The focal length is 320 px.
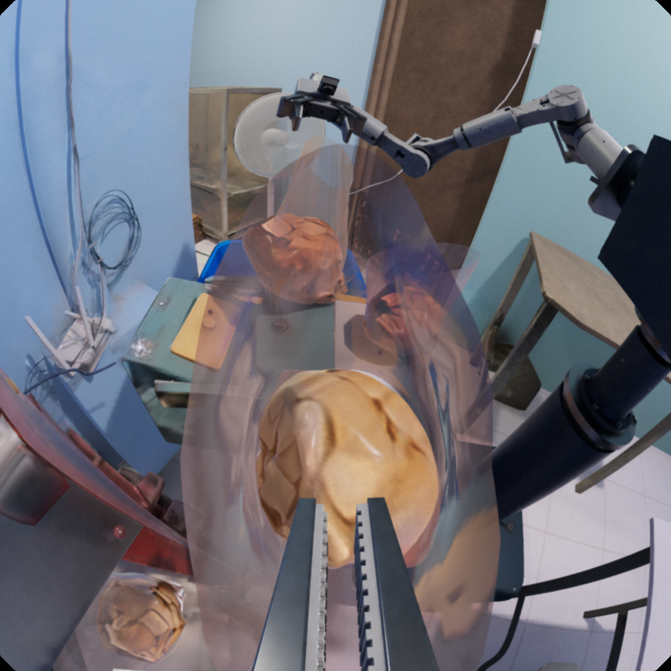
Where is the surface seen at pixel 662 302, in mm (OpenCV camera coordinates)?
(370, -37, 223)

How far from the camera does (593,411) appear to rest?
0.343m

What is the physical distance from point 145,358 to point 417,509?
33.5 centimetres

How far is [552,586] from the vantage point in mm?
519

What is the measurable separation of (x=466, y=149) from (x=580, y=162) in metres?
0.259

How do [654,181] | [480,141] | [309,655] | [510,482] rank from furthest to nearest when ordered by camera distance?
[480,141] → [510,482] → [654,181] → [309,655]

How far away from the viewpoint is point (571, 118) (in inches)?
14.76

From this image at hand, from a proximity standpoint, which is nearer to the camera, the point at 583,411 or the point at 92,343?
the point at 583,411

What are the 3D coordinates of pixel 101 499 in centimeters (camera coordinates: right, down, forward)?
(-12.3, 8.6, 12.1)

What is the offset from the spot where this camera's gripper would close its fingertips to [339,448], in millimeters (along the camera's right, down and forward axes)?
(0, -4, 64)

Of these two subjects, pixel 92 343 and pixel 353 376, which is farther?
pixel 92 343

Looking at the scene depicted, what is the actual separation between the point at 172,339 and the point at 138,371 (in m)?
0.059

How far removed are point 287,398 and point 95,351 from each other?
2.035 feet

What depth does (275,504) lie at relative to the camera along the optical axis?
0.468ft

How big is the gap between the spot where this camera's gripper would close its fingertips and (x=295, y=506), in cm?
5.7

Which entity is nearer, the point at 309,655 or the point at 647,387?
the point at 309,655

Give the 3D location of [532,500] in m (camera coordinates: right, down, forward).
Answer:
(0.375, 0.315, 0.472)

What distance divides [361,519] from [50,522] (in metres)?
0.134

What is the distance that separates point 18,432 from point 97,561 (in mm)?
98

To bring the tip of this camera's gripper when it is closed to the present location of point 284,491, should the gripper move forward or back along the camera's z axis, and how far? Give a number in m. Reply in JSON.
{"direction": "forward", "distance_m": 0.057}

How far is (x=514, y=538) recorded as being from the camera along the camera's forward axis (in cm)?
72.7

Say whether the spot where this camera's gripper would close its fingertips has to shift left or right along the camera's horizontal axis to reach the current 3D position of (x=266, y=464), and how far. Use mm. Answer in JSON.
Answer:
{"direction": "left", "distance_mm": 39}

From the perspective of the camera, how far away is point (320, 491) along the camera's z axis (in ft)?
0.425

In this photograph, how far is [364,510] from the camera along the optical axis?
0.248ft

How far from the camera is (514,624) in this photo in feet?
1.793

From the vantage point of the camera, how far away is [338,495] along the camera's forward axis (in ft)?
0.447

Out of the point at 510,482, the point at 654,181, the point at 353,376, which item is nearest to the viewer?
the point at 353,376
